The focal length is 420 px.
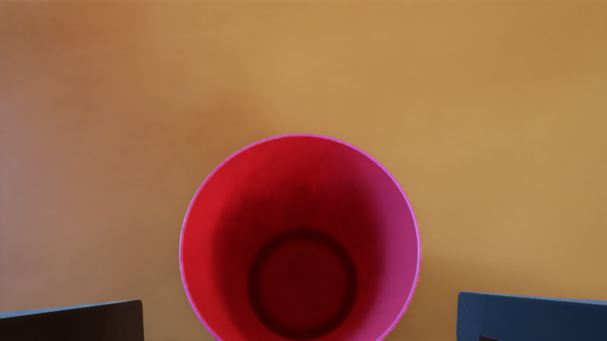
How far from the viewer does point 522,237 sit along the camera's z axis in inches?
8.74

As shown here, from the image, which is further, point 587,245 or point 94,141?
point 94,141

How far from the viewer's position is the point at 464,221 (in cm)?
22.6

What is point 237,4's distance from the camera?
291mm

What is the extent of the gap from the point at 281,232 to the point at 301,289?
0.100 ft

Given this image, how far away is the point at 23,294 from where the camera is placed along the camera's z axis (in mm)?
211

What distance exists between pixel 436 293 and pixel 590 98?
0.16 metres

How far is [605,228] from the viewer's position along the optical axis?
224 mm

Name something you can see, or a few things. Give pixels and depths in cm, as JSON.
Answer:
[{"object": "pink plastic cup", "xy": [332, 221], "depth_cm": 20.4}]

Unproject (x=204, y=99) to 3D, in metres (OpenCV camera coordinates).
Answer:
(-0.061, -0.044, 0.259)

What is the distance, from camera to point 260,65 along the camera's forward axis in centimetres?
27.0

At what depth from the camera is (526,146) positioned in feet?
0.80

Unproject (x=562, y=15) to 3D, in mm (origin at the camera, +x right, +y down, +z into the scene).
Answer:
(177, -106, 286)

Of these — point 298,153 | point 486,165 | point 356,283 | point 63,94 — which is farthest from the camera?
point 63,94

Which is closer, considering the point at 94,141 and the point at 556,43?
the point at 94,141

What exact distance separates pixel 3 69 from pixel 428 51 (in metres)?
0.28

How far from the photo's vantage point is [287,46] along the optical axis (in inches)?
10.86

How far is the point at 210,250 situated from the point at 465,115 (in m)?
0.17
